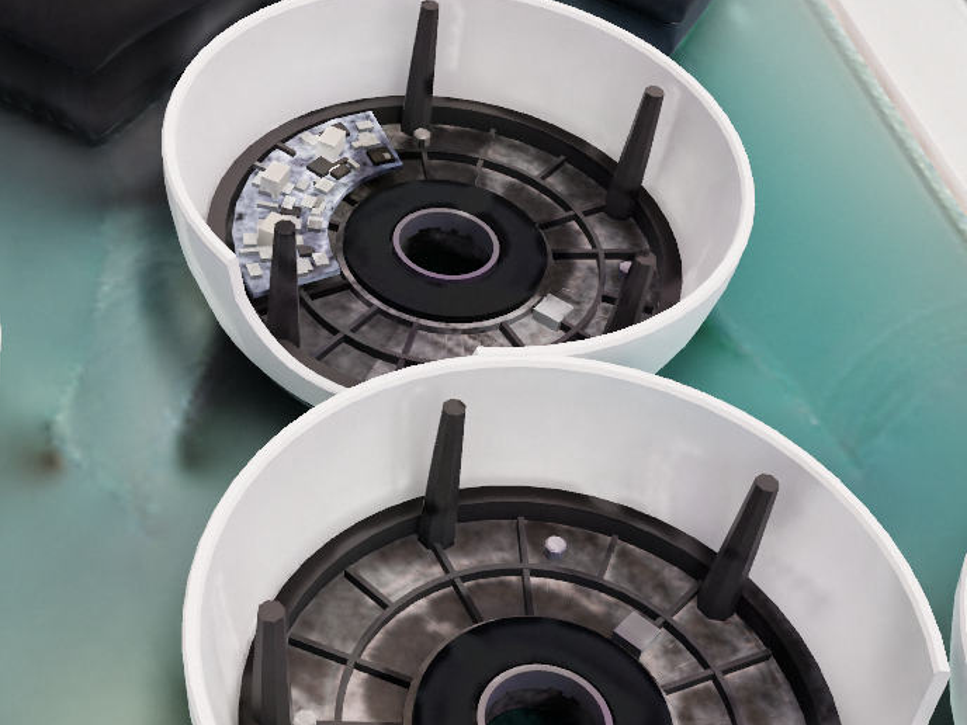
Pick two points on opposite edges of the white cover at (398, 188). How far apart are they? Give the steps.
Actual size ~ 12.1 cm
Opposite edges: (171, 211), (746, 154)
Size in pixels = sqrt((746 - 171)**2 + (211 - 154)**2) = 578 px
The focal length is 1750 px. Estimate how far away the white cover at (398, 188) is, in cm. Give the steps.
Depth = focal length * actual size / size in pixels = 1750 * 12.1 / 578 = 36.6 cm
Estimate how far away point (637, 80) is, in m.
0.388
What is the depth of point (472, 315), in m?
0.356
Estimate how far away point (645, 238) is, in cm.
38.5
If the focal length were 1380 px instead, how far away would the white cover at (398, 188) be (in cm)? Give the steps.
Depth = focal length * actual size / size in pixels = 1380 * 12.1 / 578 = 28.9 cm
